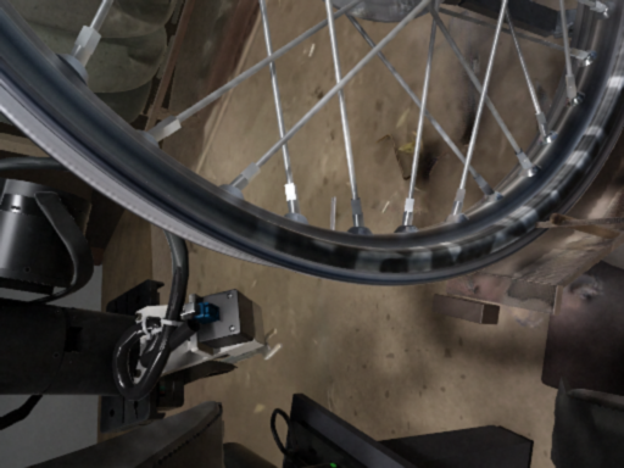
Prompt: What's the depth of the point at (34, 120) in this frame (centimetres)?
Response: Estimated at 19.4 centimetres.

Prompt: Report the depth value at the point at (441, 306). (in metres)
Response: It's 0.330 metres away.

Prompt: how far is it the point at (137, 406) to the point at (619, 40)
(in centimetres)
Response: Straight line: 44.7 centimetres.

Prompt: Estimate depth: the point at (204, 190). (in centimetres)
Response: About 18.3 centimetres from the camera.

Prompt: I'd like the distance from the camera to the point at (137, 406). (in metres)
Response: 0.324 metres, roughly.

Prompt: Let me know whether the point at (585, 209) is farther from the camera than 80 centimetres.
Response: No.

